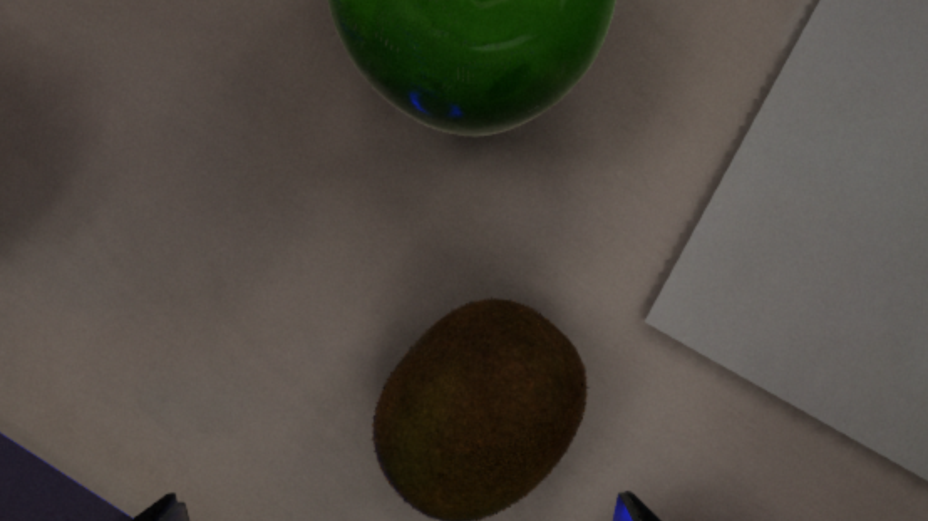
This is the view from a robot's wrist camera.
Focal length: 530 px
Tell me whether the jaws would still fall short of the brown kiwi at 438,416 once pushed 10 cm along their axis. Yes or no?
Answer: no
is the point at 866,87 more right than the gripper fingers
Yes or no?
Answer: yes
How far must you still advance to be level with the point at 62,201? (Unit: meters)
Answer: 0.116
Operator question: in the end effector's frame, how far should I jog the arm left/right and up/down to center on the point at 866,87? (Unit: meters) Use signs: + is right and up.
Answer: (0.169, 0.064)
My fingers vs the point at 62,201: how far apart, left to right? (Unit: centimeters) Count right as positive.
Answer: -12.3
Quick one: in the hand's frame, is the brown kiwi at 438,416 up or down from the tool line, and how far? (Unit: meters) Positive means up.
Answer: -0.014
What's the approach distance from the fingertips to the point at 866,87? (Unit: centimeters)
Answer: 12.9
